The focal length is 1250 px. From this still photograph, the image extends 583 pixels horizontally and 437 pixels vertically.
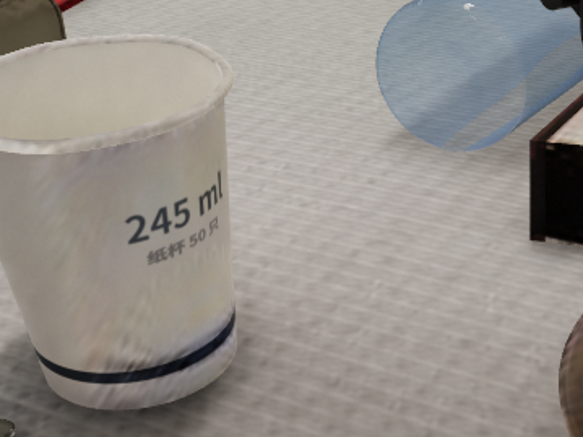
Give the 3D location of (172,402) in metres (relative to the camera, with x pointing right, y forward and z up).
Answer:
(-0.031, 0.326, -0.047)

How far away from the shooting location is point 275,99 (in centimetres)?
51.0

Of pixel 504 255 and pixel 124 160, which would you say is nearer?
pixel 124 160

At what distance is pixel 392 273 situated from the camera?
375 mm

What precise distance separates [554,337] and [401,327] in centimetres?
4.2

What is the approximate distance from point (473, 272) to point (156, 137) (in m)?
0.122

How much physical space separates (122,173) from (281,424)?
0.246ft

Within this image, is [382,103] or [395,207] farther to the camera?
[382,103]

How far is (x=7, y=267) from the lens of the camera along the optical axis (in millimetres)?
316

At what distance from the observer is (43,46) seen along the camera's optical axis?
34.4 centimetres

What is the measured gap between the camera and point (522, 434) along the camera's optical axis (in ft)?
0.984

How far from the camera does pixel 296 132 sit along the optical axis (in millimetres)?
478

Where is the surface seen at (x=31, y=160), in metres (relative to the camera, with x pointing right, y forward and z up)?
(-0.059, 0.288, 0.013)

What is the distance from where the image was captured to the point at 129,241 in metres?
0.300

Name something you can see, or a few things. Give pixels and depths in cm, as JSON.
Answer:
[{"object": "paper cup", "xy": [143, 127], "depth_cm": 28.6}]

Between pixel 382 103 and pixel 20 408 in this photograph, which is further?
pixel 382 103

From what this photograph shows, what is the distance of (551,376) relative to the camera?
1.051 feet

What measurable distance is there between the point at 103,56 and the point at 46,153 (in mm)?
71
